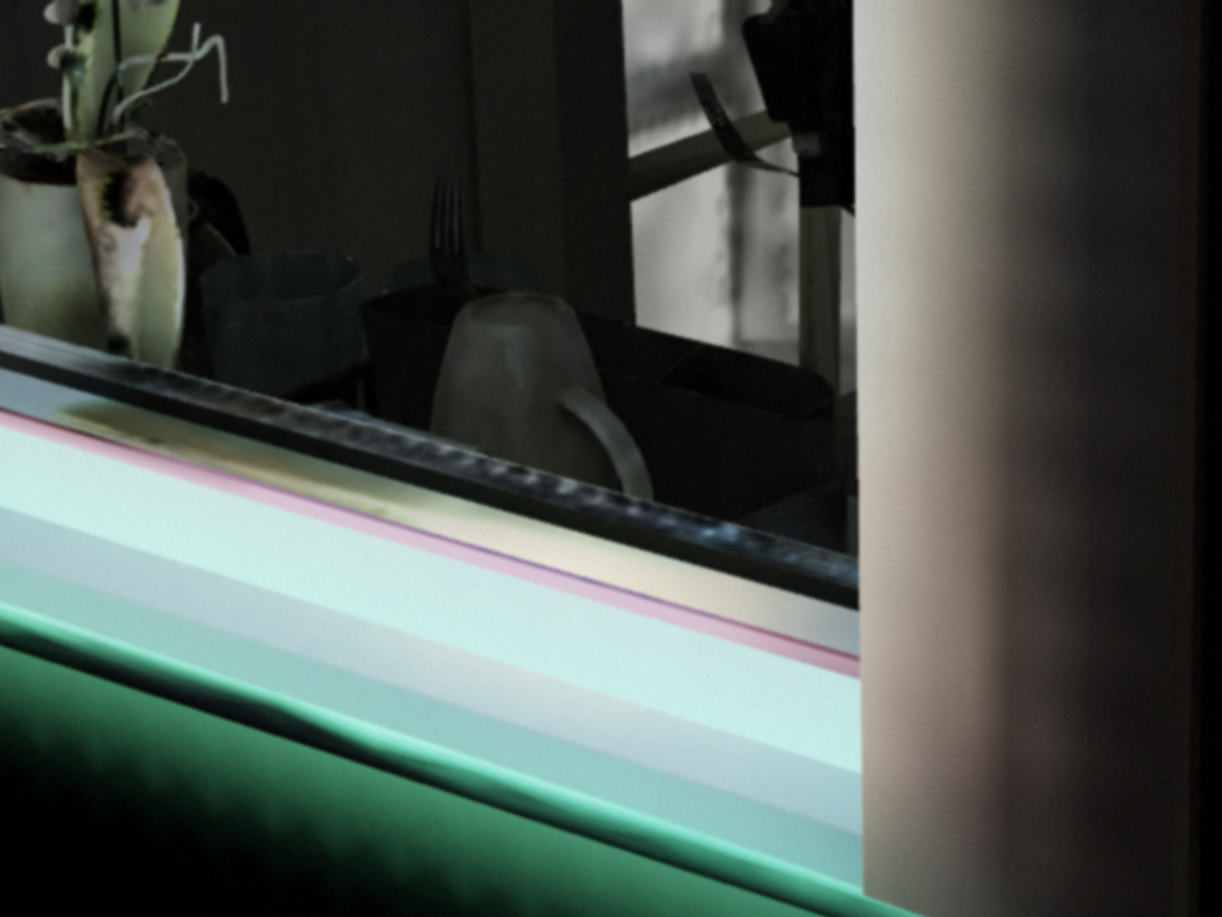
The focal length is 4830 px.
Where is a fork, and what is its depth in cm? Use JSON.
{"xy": [452, 275], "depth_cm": 241.7}
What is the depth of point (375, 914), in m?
1.783
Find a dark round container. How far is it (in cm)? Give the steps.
Location: (235, 298)
Edges: (202, 288), (363, 288)
Apparent span = 363 - 202 = 161 px
True span ≈ 8.6 cm
Depth = focal length * true span / apparent span = 4830 * 8.6 / 161 = 258.0 cm
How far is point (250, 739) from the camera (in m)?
1.807
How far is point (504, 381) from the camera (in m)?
2.319
